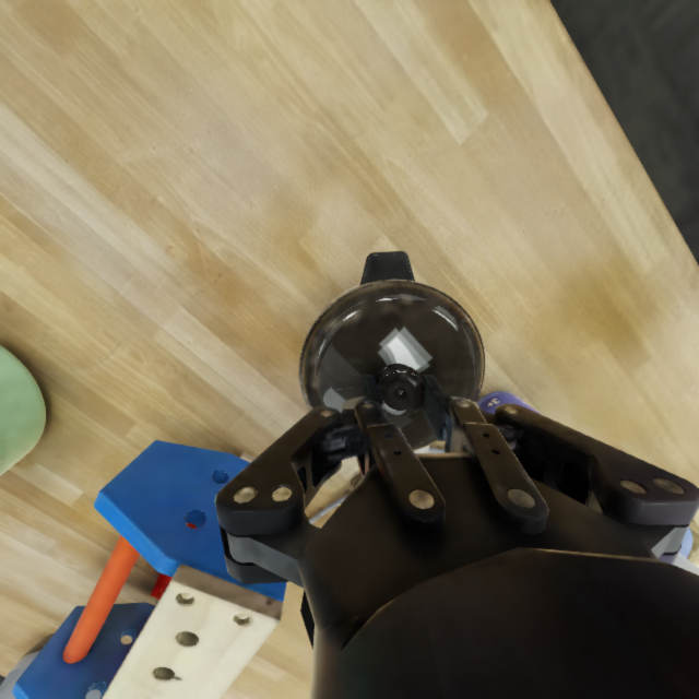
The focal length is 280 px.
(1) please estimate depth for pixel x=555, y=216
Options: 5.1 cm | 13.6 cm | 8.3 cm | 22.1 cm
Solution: 22.1 cm
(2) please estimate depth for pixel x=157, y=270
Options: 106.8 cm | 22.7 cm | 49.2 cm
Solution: 22.7 cm
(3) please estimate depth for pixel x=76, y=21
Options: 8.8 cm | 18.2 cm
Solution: 18.2 cm
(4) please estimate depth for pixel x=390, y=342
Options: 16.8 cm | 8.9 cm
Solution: 16.8 cm
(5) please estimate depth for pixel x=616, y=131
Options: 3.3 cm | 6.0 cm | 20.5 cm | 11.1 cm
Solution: 20.5 cm
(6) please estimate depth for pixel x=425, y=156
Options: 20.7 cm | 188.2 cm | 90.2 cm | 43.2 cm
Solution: 20.7 cm
